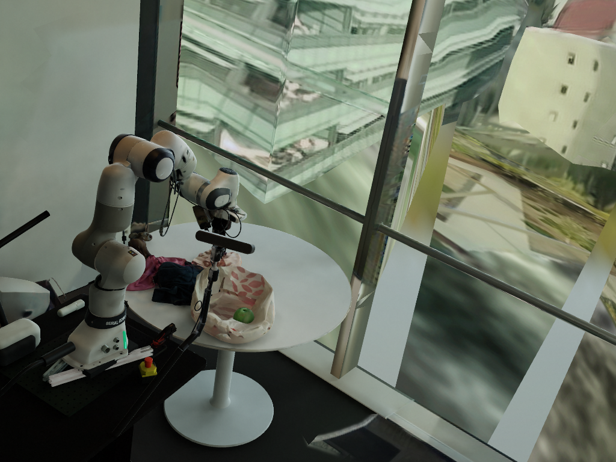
distance camera to pixel <30, 104>:
3.2 meters.
range to pixel <21, 315>:
3.0 meters.
the white rounded box located at <13, 335> depth (from camera):
2.2 meters.
pixel <21, 315> → the white rounded box located at <13, 335> length:
0.9 meters.
